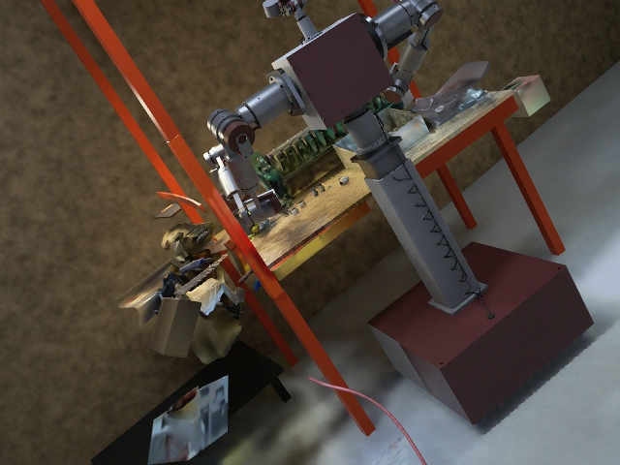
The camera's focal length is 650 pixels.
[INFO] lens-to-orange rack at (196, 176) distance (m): 2.18
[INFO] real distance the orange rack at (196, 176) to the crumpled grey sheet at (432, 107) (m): 1.28
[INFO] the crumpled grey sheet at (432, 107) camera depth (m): 2.96
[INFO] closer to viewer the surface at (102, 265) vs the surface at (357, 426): surface at (357, 426)
